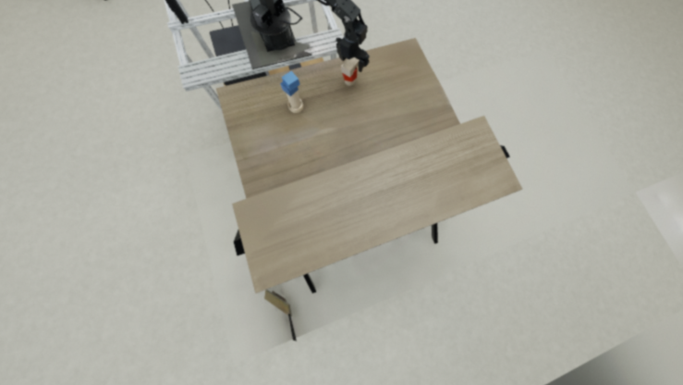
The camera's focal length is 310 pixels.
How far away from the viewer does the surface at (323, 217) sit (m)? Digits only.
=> 0.709
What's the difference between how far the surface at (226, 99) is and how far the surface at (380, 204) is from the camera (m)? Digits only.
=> 0.234
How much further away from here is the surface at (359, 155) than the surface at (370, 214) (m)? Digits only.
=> 0.181
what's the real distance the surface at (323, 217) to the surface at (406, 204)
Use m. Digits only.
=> 0.187
